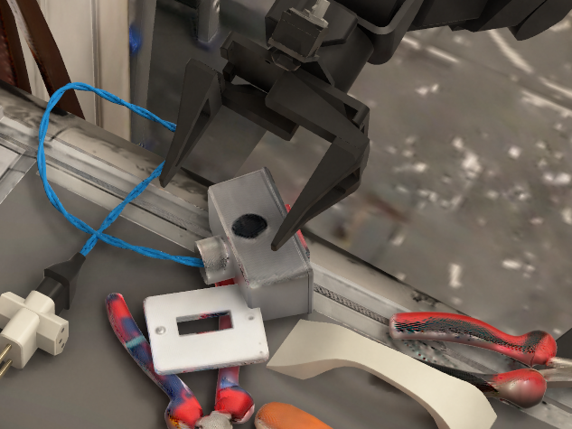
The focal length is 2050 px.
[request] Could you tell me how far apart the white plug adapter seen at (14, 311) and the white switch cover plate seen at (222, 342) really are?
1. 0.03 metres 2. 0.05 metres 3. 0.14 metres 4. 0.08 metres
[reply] 3
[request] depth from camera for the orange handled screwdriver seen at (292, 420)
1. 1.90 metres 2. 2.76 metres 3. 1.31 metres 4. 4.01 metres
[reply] 3
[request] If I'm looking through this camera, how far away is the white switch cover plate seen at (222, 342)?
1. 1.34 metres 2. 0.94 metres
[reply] 1
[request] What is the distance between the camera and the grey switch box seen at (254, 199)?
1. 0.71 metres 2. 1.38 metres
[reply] 2
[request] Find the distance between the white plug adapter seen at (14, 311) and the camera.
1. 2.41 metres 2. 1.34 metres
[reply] 2
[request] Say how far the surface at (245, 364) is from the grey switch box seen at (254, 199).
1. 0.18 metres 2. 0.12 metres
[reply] 2
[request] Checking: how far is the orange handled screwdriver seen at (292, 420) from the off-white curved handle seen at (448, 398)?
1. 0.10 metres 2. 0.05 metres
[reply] 1
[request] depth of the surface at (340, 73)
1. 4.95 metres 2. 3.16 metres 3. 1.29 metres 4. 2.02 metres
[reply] 3
